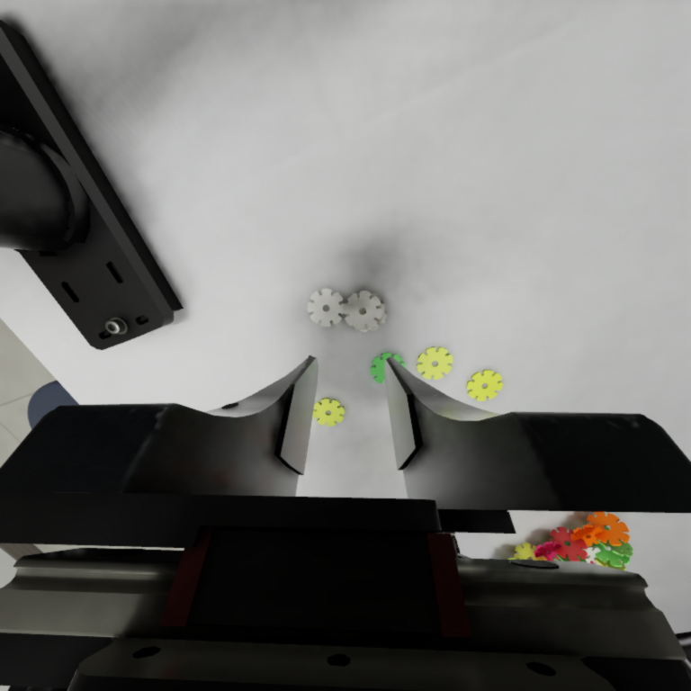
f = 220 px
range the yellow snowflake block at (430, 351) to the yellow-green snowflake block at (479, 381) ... 2.2in
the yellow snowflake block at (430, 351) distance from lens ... 7.7in
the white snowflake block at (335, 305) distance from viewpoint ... 7.3in
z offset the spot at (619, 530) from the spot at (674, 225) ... 2.8in
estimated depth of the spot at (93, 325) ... 6.6in
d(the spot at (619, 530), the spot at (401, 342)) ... 12.2in
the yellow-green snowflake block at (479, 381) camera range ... 8.0in
